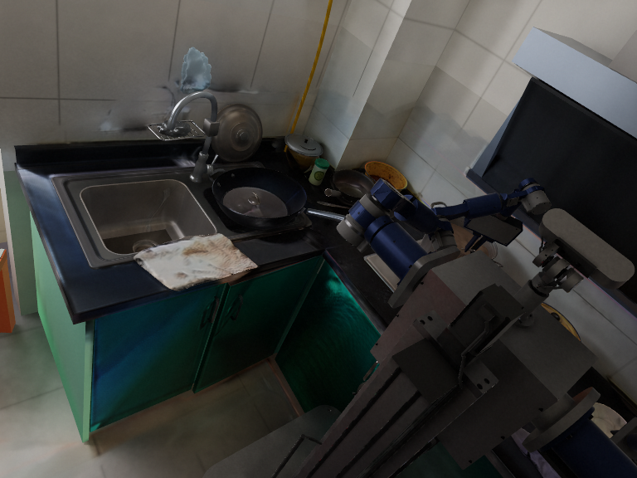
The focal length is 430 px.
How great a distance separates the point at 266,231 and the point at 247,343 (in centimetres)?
49.8

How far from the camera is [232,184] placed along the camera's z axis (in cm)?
165.5

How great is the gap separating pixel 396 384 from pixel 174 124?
1020 millimetres

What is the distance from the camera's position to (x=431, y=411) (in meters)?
0.687

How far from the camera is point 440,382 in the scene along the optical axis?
0.612 metres

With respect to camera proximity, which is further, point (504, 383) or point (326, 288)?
point (326, 288)

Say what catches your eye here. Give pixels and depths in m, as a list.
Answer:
- grey tap (213, 124): 1.440 m
- cream cloth (171, 265): 1.254 m
- green cabinet door (257, 301): 1.526 m
- metal pot lid (238, 134): 1.671 m
- black wok (270, 178): 1.706 m

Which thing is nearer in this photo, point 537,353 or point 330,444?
point 537,353

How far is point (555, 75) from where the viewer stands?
1.193 metres

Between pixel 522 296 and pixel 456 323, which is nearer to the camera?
pixel 456 323

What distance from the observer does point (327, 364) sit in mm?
1663

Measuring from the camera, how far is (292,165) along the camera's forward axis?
73.17 inches

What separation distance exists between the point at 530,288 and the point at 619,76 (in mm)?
724

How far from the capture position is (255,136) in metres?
1.732

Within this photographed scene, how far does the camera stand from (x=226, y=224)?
171.7 centimetres

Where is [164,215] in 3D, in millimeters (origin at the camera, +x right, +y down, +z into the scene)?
(-580, -89, 1637)

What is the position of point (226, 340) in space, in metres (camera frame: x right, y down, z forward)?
(-0.335, 0.371, 1.586)

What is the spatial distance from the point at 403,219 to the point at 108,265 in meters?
0.796
